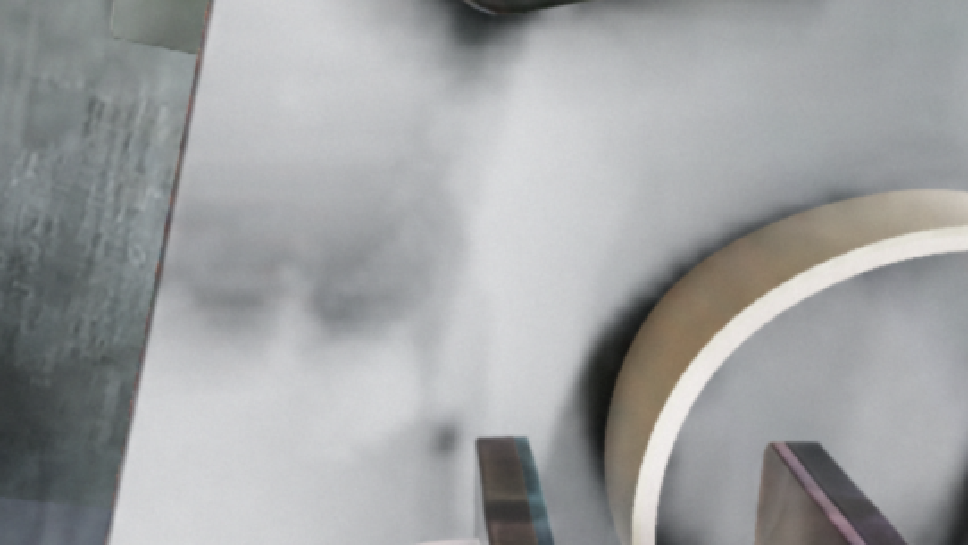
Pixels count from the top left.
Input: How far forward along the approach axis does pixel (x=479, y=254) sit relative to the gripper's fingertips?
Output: 1.8cm.
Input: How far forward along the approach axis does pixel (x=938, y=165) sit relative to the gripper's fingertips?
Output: 3.2cm.
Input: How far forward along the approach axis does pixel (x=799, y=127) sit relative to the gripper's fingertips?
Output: 2.8cm.
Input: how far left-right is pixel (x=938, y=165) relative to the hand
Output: About 4.7cm right, I think.
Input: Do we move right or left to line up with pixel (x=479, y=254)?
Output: Left!
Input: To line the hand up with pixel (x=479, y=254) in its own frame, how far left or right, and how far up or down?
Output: Shift 2.2cm left and 3.0cm up.
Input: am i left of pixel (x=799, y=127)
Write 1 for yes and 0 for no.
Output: 1
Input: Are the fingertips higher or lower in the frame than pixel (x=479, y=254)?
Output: In the frame, the fingertips appear lower than pixel (x=479, y=254).
